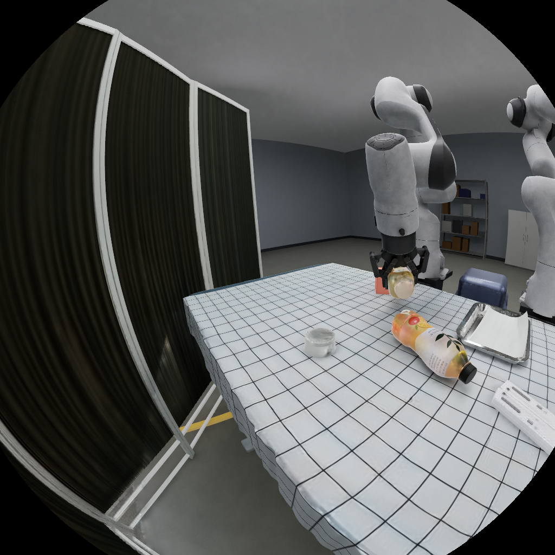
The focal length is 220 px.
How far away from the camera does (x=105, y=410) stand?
0.439 metres

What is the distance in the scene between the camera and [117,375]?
505mm

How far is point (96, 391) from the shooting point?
0.426 m

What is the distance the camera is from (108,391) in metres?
0.465

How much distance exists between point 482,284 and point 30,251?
133.3 cm

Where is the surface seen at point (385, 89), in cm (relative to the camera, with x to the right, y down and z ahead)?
(28.0, -48.8, 38.6)

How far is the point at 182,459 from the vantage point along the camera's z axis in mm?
702

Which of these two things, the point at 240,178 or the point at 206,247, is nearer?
the point at 206,247

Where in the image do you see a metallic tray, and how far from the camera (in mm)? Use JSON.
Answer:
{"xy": [462, 333], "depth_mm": 356}

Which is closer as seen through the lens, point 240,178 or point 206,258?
point 206,258

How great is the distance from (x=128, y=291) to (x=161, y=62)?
36.56 inches

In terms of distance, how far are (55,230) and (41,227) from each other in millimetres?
41

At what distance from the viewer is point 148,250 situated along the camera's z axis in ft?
2.220

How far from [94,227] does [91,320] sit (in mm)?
249

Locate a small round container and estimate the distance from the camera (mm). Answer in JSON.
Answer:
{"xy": [314, 353], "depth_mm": 390}

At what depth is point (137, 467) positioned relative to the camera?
0.480 metres

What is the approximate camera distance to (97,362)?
1.466 ft

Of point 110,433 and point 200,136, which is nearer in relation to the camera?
point 110,433

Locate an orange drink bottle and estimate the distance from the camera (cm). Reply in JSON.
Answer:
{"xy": [441, 347], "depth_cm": 27.2}

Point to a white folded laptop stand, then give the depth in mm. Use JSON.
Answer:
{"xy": [503, 393], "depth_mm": 177}

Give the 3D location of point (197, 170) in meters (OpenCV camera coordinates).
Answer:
(-0.372, -0.492, 0.910)
